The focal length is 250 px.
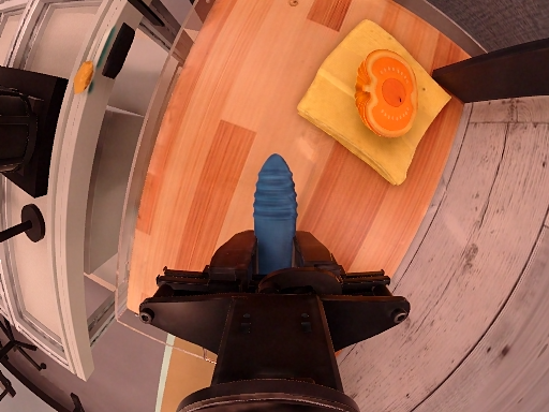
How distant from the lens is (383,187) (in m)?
0.193

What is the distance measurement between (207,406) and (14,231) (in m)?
0.394

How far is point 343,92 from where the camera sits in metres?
0.166

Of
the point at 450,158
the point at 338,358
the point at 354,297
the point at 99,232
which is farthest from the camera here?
the point at 99,232

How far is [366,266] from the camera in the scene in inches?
8.27

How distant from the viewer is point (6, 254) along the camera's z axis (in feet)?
0.823

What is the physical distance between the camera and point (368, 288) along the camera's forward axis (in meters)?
0.097

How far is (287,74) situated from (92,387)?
80.75 inches

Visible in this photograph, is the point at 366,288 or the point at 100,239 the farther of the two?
the point at 100,239

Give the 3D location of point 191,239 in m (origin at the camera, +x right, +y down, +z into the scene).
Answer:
(-0.072, 0.029, 0.203)

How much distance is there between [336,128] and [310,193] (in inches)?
2.18

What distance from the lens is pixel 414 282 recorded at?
7.06 inches

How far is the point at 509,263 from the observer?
0.095 m

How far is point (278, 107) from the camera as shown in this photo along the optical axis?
0.177 meters

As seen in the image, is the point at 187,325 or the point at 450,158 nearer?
the point at 187,325

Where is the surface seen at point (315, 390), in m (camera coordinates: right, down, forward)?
(0.007, 0.030, 0.032)

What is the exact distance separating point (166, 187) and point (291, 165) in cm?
10.4
